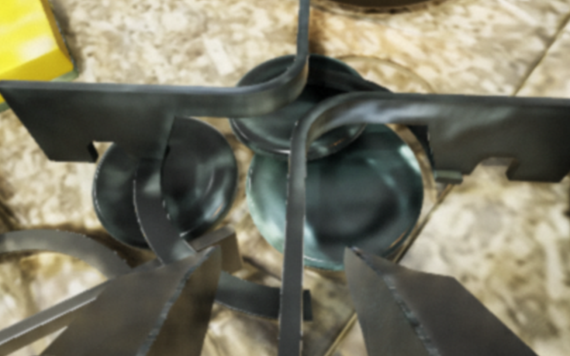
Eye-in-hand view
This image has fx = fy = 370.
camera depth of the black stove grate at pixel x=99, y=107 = 140 mm
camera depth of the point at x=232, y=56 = 233 mm
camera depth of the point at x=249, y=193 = 184 mm
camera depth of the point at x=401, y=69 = 221 mm
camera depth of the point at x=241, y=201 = 190 mm
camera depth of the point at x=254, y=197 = 183 mm
